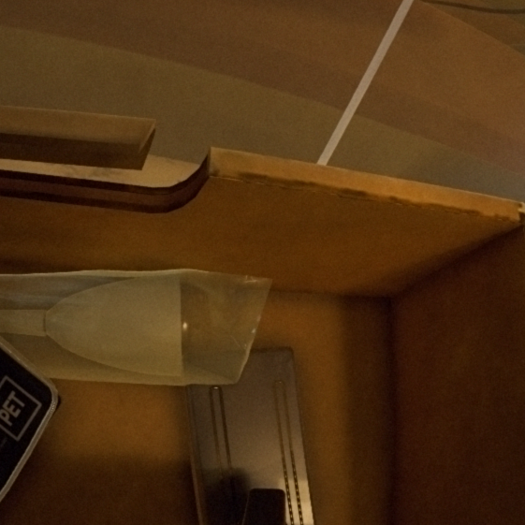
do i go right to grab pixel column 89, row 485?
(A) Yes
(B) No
(B) No
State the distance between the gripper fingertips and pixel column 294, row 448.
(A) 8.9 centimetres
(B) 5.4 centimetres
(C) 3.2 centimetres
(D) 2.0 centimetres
(C) 3.2 centimetres
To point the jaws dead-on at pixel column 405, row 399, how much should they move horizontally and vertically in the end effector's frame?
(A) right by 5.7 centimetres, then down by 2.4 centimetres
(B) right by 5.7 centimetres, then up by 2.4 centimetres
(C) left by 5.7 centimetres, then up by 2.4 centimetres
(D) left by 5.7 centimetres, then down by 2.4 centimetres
(B) right by 5.7 centimetres, then up by 2.4 centimetres
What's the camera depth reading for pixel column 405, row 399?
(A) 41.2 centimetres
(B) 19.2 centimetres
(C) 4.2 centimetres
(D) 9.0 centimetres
(B) 19.2 centimetres
